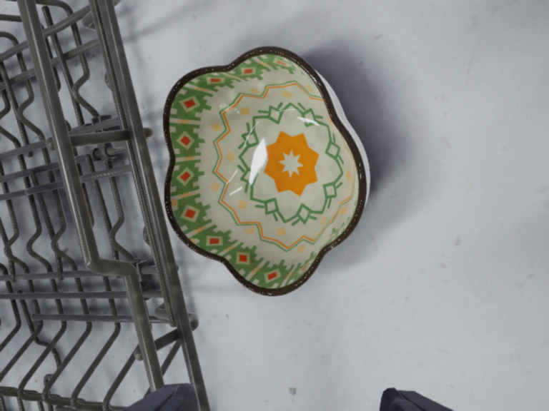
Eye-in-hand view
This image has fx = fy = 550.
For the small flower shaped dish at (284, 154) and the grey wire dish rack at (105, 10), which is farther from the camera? the small flower shaped dish
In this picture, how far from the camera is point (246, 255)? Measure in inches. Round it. 10 in
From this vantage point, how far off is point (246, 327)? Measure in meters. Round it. 0.29 m
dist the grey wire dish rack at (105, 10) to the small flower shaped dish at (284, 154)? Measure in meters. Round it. 0.10 m
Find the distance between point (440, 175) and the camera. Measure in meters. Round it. 0.22 m
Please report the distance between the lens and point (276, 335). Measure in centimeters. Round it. 28 cm
